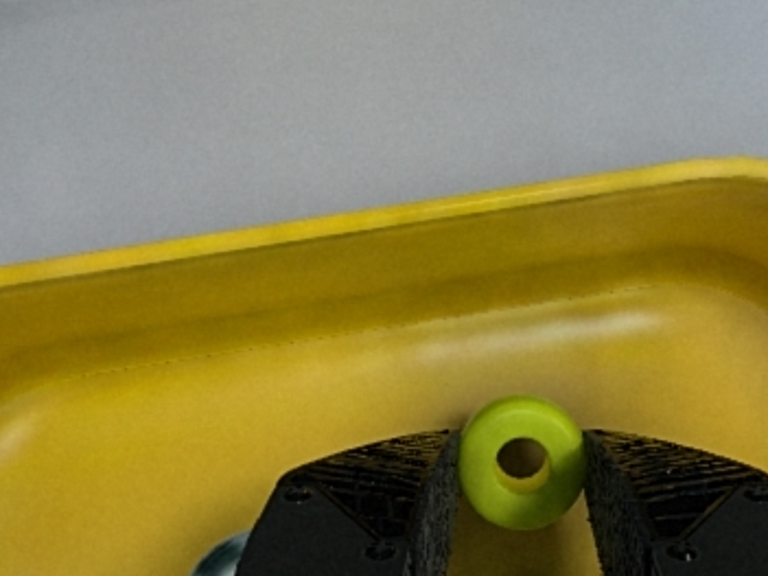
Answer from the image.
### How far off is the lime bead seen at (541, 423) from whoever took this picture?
About 182 mm.

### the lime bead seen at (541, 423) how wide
Close to 27 mm.

